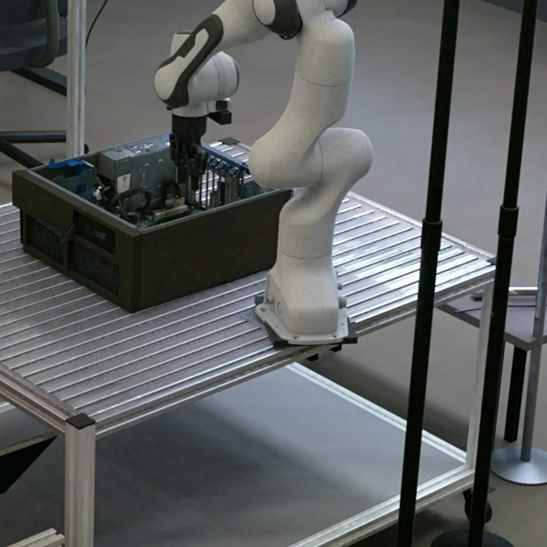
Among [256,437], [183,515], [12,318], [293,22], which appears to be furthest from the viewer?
[256,437]

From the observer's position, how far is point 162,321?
13.871ft

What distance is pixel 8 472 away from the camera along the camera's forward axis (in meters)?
3.790

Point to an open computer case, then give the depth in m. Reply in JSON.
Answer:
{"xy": [217, 245], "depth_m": 4.347}

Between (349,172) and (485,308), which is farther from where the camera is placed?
(485,308)

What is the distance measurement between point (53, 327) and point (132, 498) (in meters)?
0.569

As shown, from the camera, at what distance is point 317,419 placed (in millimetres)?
4946

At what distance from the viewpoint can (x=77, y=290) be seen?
434.6cm

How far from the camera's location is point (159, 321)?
422.5 cm

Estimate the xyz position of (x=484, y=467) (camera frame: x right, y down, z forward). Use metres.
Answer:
(0.463, 0.426, 4.598)

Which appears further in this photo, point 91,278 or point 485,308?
point 485,308

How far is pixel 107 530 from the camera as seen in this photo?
445.7 cm

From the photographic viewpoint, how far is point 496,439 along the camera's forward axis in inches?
205.15

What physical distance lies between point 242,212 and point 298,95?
1.405ft

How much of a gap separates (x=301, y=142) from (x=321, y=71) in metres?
0.155

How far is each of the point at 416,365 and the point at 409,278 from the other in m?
0.224

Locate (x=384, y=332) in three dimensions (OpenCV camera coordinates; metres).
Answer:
(0.303, 0.160, 5.722)

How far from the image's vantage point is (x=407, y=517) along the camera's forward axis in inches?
176.94
